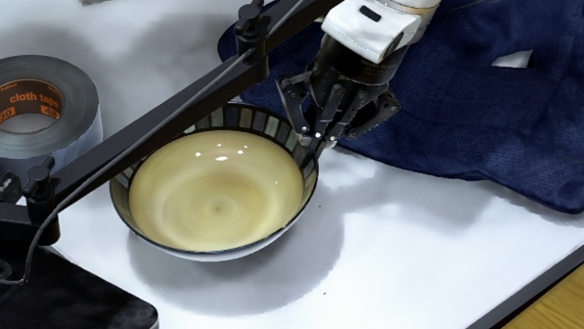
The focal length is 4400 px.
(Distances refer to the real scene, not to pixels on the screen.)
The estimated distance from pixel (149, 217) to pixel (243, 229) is 0.1 metres.
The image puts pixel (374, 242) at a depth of 4.2 metres.
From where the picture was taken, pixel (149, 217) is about 4.2 metres away.
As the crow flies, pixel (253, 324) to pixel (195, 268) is 0.1 metres.
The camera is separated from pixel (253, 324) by 4.2 metres.
